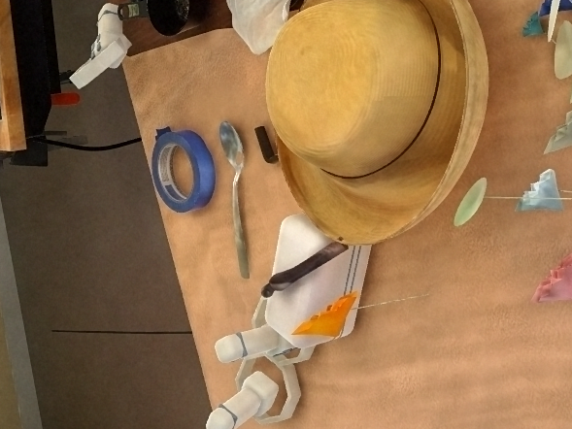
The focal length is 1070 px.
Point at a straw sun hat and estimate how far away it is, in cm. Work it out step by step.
Pixel: (383, 76)
Opposite edges: (281, 27), (469, 159)
Span in pixels = sqrt((469 - 281)^2 + (159 - 27)^2) = 230 px
Real span: about 22.4 cm
Distance = focal length * real span / span in pixels = 1070 * 22.4 / 230 = 104.2 cm
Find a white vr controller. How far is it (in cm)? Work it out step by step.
Pixel: (248, 402)
Opposite edges: (240, 365), (257, 422)
Span in pixels = sqrt((257 - 240)^2 + (422 - 365)^2) = 59 px
Real span: about 7.3 cm
Distance = focal length * real span / span in pixels = 1070 * 7.3 / 59 = 132.4 cm
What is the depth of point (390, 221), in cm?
108.8
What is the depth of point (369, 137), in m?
0.986
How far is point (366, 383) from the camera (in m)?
1.226
